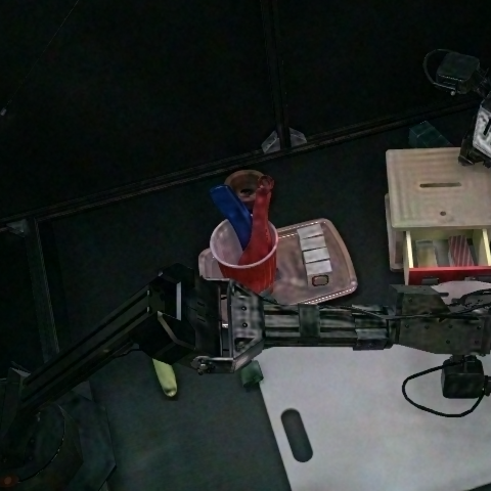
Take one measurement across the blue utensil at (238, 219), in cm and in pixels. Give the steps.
Actual size ≈ 9.2 cm
Opposite edges: (218, 185), (250, 239)
Size in the image = √((250 − 218)² + (239 − 185)²) = 63 px
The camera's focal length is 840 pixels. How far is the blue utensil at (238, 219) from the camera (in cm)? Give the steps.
Depth = focal length × actual size / size in the image = 840 × 9.2 / 63 = 122.7 cm
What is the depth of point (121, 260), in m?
1.31
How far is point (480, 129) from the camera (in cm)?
111.4
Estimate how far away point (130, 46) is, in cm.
118.5
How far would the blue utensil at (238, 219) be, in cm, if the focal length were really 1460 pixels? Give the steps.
Depth = focal length × actual size / size in the image = 1460 × 9.2 / 63 = 213.2 cm
